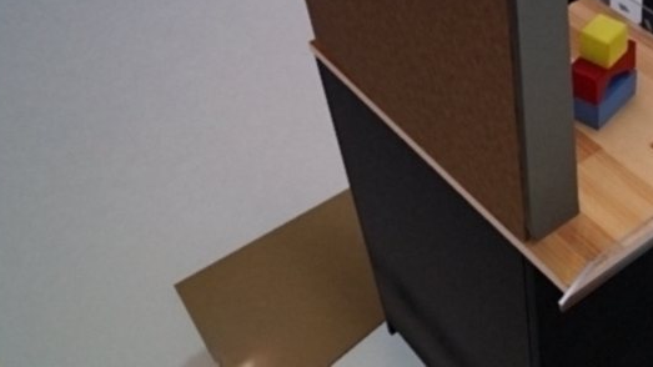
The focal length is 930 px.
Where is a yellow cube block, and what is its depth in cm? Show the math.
Position in the image: (602, 41)
Endpoints: (594, 63), (612, 18)
Size in pixels = sqrt((612 - 594)**2 + (63 - 18)**2) = 48 px
Actual size ~ 4.0 cm
Distance = focal length * actual size / size in pixels = 930 * 4.0 / 48 = 77.5 cm
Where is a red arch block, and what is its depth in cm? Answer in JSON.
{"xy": [588, 86], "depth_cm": 77.1}
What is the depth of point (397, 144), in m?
0.867
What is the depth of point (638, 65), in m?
0.853
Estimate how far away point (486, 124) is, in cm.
67.4
